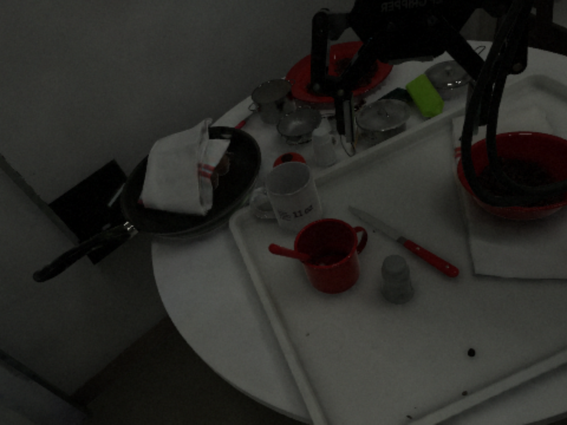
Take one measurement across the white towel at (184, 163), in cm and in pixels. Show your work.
Actual span ≈ 18.1 cm
Edges: (171, 212), (195, 126)
Apparent span = √((195 - 171)² + (212 - 126)²) = 89 px
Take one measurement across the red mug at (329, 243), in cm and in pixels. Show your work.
Actual span ≈ 11.1 cm
Edges: (320, 291), (335, 218)
Apparent span = √((335 - 320)² + (291 - 218)²) = 75 px
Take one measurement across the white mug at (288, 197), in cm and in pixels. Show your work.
Actual span ≈ 12.0 cm
Edges: (250, 208), (316, 190)
Apparent span = √((316 - 250)² + (208 - 190)²) = 68 px
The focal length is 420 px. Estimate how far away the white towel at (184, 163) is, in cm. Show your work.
Depth = focal length × actual span / apparent span = 420 × 18.1 / 89 = 85.4 cm
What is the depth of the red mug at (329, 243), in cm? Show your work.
Depth = focal length × actual span / apparent span = 420 × 11.1 / 75 = 62.2 cm
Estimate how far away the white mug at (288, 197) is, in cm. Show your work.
Depth = focal length × actual span / apparent span = 420 × 12.0 / 68 = 74.1 cm
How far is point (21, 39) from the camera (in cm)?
87.3
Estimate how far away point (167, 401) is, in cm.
139.4
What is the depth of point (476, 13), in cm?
175.9
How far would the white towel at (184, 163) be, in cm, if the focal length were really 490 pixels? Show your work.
Depth = focal length × actual span / apparent span = 490 × 18.1 / 89 = 99.7 cm
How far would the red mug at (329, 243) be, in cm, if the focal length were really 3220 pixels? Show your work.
Depth = focal length × actual span / apparent span = 3220 × 11.1 / 75 = 476.6 cm
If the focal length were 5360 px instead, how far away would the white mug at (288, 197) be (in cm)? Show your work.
Depth = focal length × actual span / apparent span = 5360 × 12.0 / 68 = 945.9 cm
